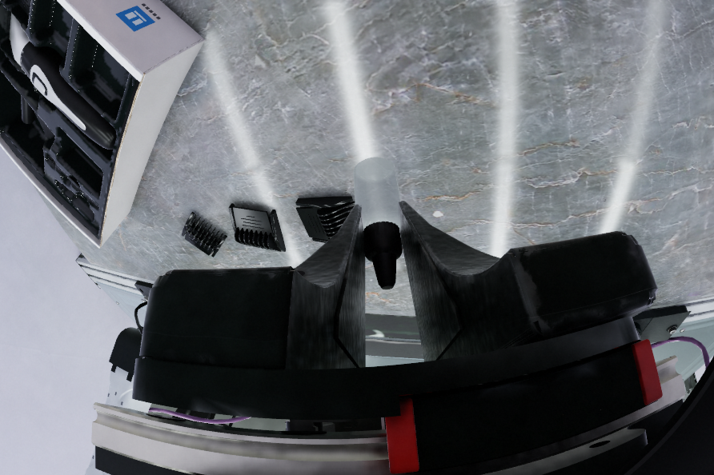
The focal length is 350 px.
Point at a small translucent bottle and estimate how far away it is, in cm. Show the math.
Location: (380, 180)
Opposite edges: (354, 195), (399, 192)
Size in the image = sqrt((399 - 354)**2 + (195 - 192)**2) = 45 px
Actual size ~ 1.9 cm
Distance = focal length * actual size / size in the image = 350 * 1.9 / 45 = 14.8 cm
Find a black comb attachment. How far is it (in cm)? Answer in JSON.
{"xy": [258, 222], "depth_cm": 29.4}
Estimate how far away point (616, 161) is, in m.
0.20
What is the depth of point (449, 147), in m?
0.22
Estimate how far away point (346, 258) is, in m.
0.09
